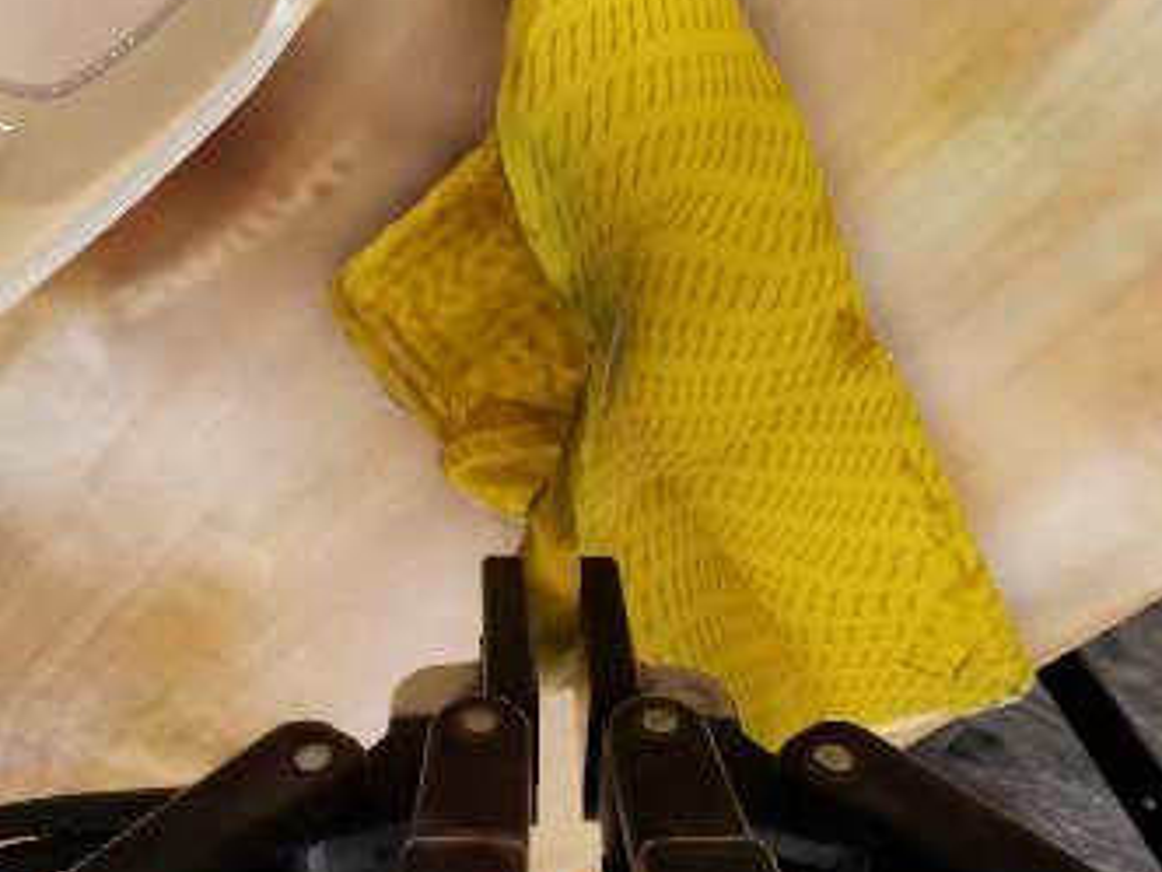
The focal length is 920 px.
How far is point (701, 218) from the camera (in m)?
0.151
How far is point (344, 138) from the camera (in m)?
0.173
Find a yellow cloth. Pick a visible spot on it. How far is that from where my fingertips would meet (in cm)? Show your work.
Where the fingertips would meet: at (549, 609), depth ≈ 15.3 cm
Yellow cloth: at (677, 176), depth ≈ 14.4 cm
Forward = object depth - fingertip depth = 14.4 - 15.3 = -0.9 cm
Right of the fingertips ≈ 1.9 cm
Down from the fingertips ≈ -6.9 cm
Total distance = √(forward² + right² + down²) = √((-0.9)² + 1.9² + (-6.9)²) = 7.2 cm
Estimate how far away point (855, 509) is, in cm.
19.1
